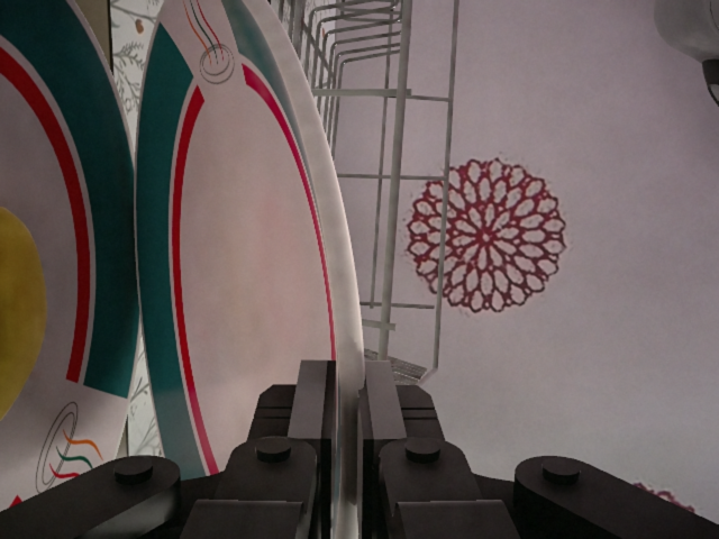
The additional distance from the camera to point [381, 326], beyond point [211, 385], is 5 inches.
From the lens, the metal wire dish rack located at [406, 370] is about 24 inches away.
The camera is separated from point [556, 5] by 33 inches.
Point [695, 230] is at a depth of 34 inches.
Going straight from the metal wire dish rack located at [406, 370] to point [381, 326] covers 9 inches.
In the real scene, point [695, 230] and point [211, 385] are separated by 28 inches, point to point.
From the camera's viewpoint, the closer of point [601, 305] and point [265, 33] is point [265, 33].
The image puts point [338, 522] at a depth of 6 inches.
